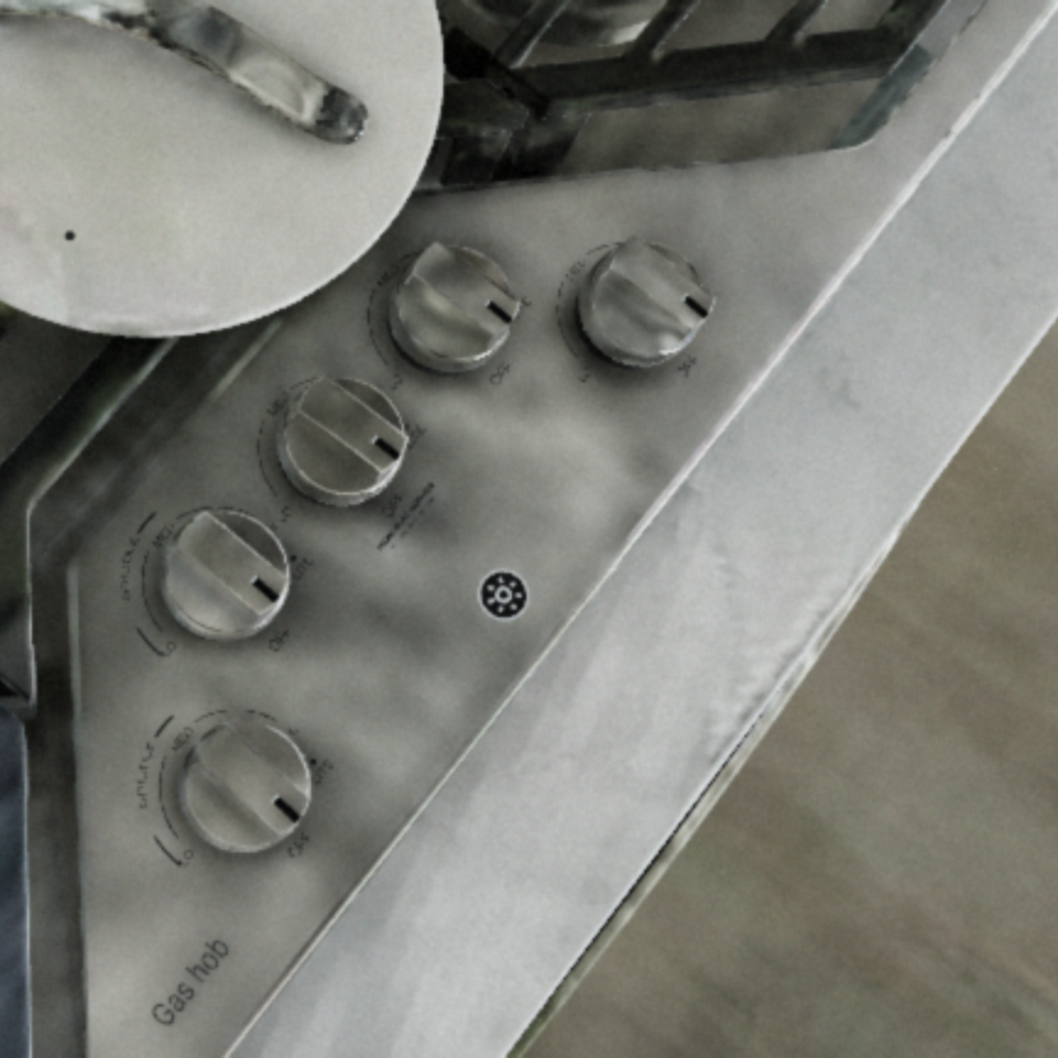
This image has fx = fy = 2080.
What width must the gripper clear to close on the stove knob at (x=202, y=564)? Don't use digits. -> four centimetres
Need depth of the stove knob at (x=202, y=564) from the camera. Don't use digits. -> sixty-seven centimetres
